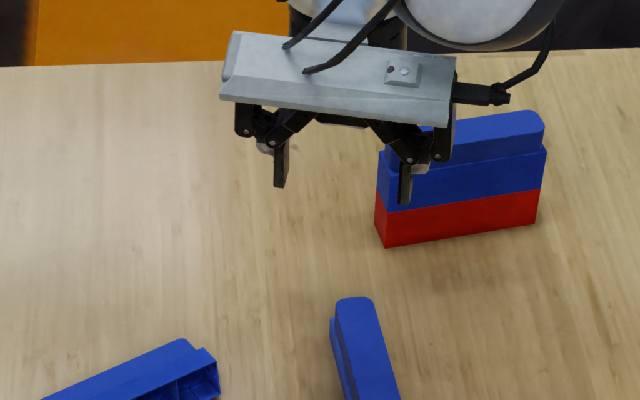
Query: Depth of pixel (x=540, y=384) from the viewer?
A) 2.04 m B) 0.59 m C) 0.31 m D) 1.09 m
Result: D) 1.09 m
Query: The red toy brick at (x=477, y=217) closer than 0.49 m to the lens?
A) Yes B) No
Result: B) No
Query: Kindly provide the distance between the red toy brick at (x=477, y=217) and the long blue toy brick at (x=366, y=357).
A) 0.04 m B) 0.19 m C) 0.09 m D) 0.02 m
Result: B) 0.19 m
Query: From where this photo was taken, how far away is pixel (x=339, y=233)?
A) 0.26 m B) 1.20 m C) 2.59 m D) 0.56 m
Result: B) 1.20 m
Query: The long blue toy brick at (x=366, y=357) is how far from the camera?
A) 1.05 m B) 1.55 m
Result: A) 1.05 m
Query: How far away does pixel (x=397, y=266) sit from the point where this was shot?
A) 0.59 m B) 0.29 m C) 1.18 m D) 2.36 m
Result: C) 1.18 m
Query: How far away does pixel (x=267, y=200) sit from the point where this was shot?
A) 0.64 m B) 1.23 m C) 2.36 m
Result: B) 1.23 m
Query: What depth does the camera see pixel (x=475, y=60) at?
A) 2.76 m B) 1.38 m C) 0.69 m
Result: B) 1.38 m
